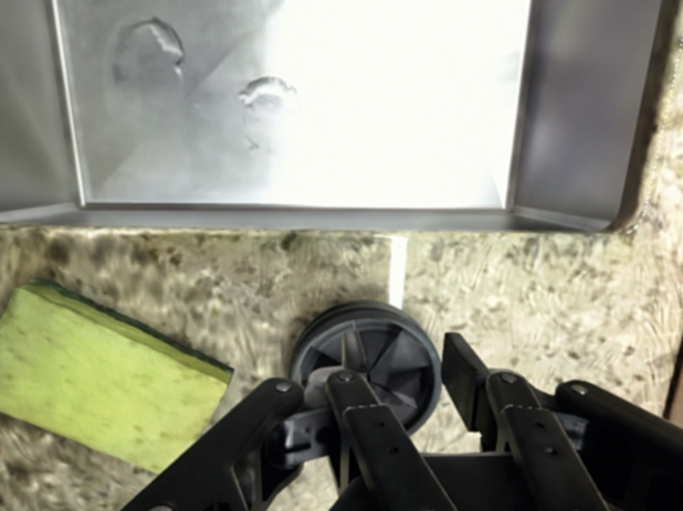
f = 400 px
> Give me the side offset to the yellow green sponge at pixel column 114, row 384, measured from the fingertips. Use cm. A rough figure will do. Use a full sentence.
In the left-right direction, the yellow green sponge at pixel column 114, row 384 is displaced from the claw by 14 centimeters to the left.
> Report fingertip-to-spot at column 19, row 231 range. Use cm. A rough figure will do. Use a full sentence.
The spot at column 19, row 231 is located 20 centimeters from the end effector's fingertips.
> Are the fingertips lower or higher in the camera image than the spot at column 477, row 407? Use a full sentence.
The fingertips are higher in the camera image.
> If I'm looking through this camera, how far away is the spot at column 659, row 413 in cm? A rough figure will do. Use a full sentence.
From the viewpoint of this photo, the spot at column 659, row 413 is 26 centimeters away.
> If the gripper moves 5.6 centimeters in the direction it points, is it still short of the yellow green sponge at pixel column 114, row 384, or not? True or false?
false
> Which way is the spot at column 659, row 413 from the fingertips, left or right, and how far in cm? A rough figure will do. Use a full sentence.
The lateral move that lines the hand up with the spot at column 659, row 413 is 18 centimeters to the right.
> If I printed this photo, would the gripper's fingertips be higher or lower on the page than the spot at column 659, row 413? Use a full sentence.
In the photo, the gripper's fingertips appear higher than the spot at column 659, row 413.
